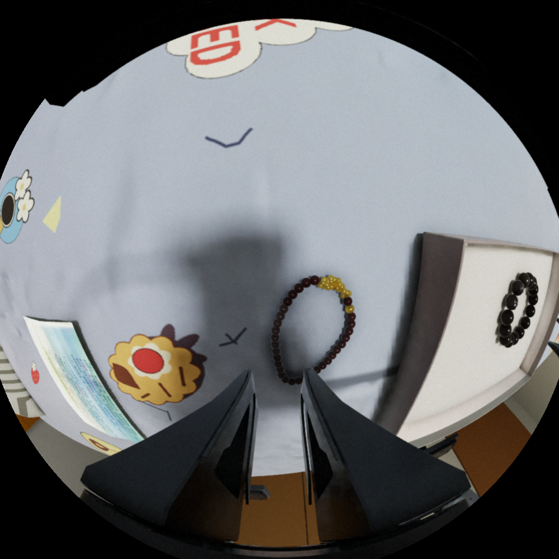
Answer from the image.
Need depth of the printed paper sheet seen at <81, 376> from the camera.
Somewhere near 120 millimetres.

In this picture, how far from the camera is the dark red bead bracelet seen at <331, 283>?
Roughly 105 millimetres from the viewpoint.

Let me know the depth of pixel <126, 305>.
Around 114 millimetres.

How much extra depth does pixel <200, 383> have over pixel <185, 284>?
Pixel <200, 383> is farther by 20 millimetres.

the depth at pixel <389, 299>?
115 millimetres from the camera.

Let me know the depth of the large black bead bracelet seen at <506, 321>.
101 millimetres from the camera.

